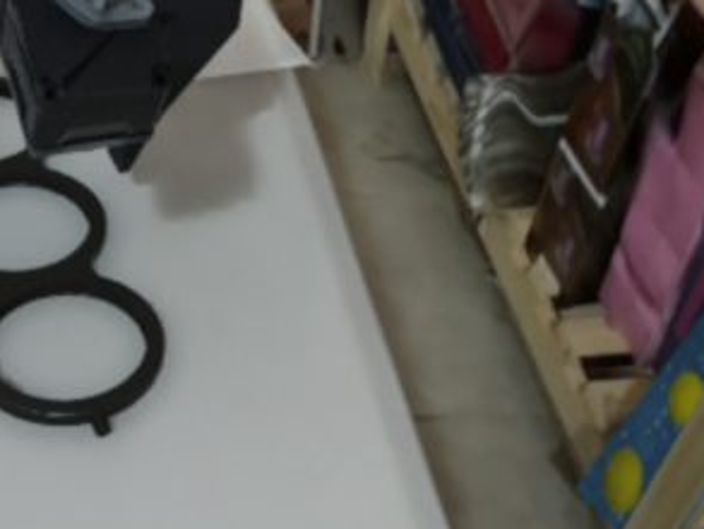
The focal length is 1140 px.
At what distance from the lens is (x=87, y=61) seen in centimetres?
20.9

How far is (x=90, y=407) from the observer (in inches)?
12.06

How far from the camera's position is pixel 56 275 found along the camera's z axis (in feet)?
1.11

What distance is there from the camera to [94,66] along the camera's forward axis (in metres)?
0.21

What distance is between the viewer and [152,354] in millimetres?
323

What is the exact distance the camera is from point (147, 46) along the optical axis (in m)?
0.21

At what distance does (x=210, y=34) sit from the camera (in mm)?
303

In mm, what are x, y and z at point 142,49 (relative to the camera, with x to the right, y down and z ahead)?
(-39, -40, 214)

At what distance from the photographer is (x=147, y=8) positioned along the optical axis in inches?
8.45

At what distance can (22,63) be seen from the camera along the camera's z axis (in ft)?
0.70

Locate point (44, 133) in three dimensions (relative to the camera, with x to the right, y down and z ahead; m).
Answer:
(-0.058, -0.025, 0.215)

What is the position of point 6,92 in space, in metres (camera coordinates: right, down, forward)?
(-0.123, -0.061, 0.405)
